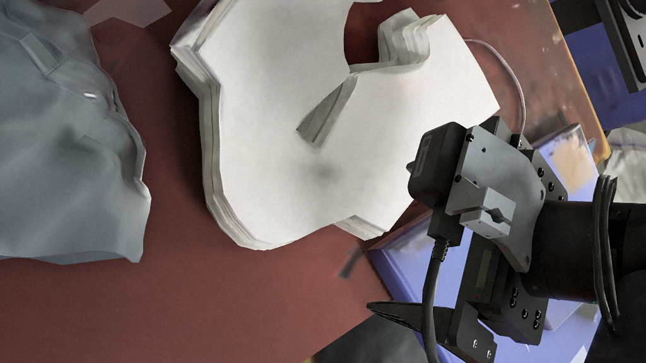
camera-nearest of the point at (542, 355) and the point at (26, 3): The point at (26, 3).
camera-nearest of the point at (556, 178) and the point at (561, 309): The point at (556, 178).
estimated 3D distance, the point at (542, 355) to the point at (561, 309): 1.8 inches.
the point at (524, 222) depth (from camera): 16.1 inches.
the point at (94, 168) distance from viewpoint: 17.8 inches.
